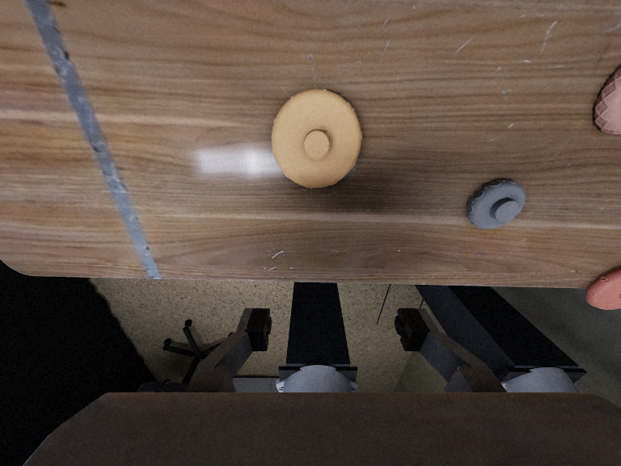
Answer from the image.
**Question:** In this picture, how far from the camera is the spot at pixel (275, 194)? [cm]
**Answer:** Roughly 24.3 cm.

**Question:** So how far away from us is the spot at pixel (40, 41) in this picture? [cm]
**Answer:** Roughly 17.6 cm.

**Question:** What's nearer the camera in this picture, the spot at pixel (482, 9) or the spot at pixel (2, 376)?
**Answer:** The spot at pixel (482, 9).

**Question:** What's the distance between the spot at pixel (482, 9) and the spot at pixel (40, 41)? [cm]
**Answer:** Roughly 38.6 cm.

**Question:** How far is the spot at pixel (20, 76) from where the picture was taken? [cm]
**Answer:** Roughly 18.8 cm.

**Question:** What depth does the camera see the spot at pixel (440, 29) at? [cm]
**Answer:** Roughly 17.2 cm.

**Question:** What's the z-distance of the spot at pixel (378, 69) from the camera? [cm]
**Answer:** Roughly 18.5 cm.

